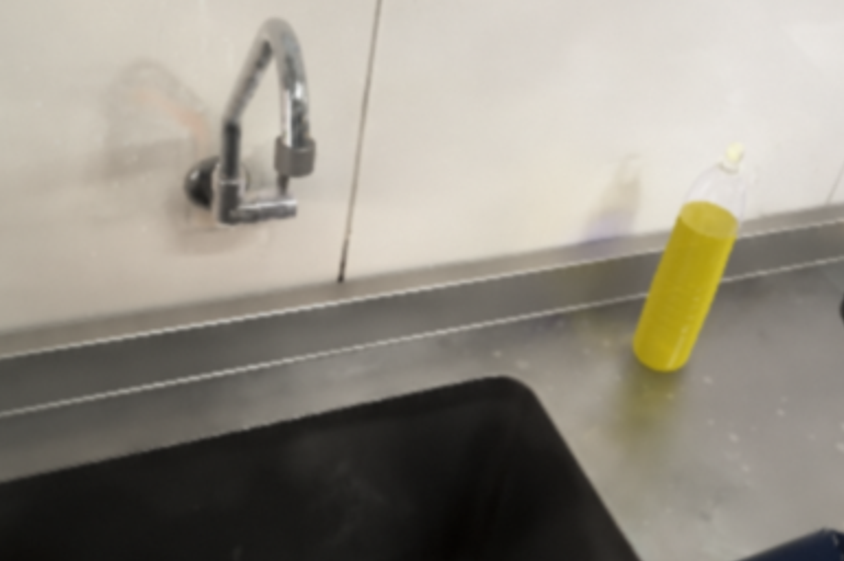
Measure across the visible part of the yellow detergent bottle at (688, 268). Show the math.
Real size ≈ 5.4 cm
Endpoints: (662, 258), (718, 279)
Size in pixels = √((718 - 662)² + (279 - 258)²) = 60 px
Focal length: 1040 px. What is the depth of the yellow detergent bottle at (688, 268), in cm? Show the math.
Distance from the camera = focal length · real size / size in pixels = 1040 · 5.4 / 60 = 93.6 cm
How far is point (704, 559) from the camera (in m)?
0.83
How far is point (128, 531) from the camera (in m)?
0.85
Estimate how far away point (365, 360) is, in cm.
93.4
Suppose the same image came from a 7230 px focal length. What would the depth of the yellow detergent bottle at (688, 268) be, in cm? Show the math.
Distance from the camera = focal length · real size / size in pixels = 7230 · 5.4 / 60 = 650.7 cm
